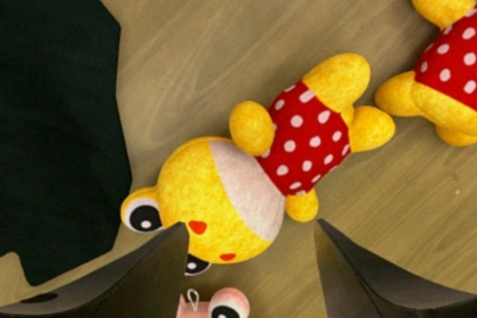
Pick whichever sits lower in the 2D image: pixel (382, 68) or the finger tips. The finger tips
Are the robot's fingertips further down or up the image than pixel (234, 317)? Up
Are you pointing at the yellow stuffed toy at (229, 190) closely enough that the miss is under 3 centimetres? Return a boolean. False
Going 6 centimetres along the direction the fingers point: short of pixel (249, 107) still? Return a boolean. True
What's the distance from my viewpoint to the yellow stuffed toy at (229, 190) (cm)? 23.7
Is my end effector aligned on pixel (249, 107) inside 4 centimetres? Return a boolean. True
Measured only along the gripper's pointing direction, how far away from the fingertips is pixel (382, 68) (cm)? 18.3
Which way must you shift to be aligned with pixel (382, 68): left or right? right
